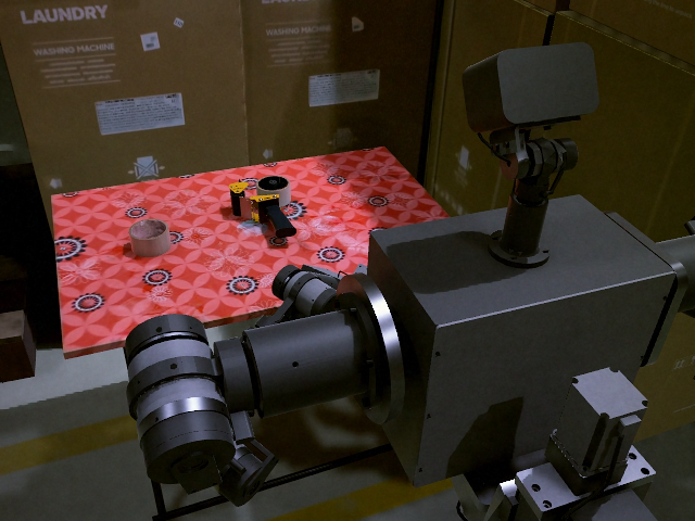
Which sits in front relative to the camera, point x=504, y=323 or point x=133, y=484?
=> point x=504, y=323
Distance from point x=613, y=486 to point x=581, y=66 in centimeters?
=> ~42.0 cm
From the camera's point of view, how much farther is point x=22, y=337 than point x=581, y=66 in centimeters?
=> ~148.5 cm
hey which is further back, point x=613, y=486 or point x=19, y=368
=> point x=19, y=368
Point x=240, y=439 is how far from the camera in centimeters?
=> ~65.8 cm
